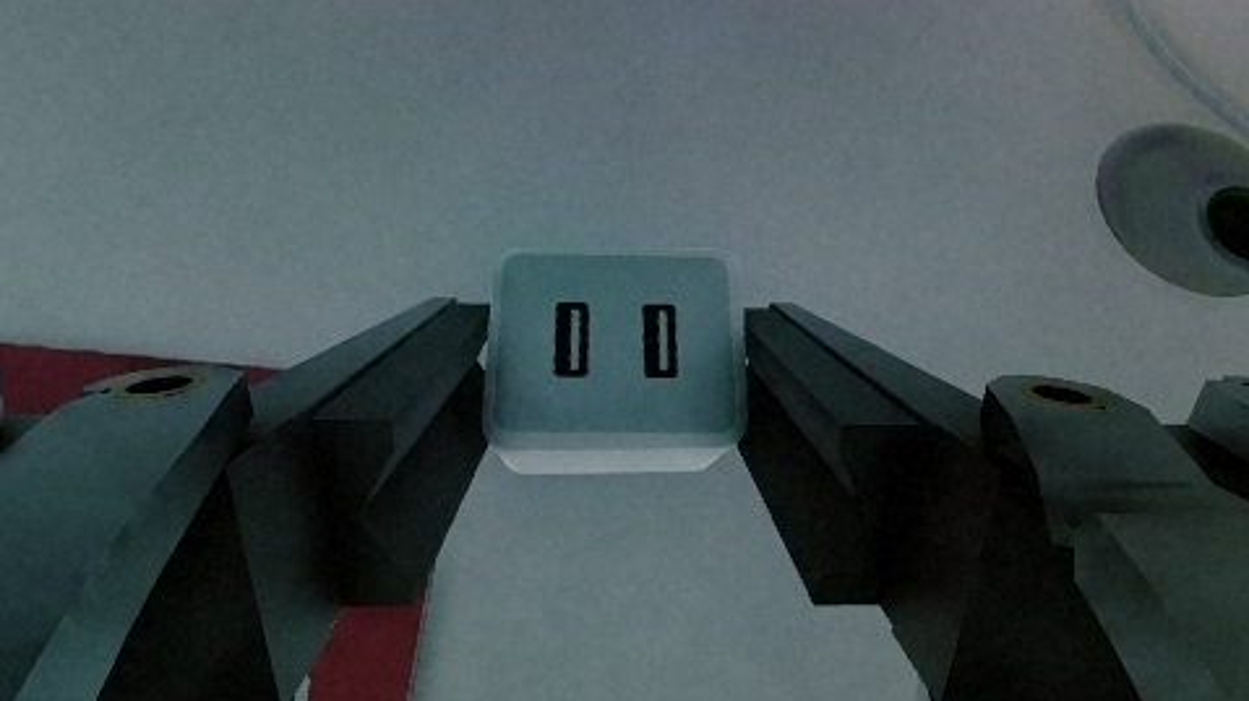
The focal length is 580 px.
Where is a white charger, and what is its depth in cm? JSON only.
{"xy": [614, 360], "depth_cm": 9.2}
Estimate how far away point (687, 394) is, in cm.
9.1
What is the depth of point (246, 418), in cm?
4.7
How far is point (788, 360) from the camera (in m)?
0.07
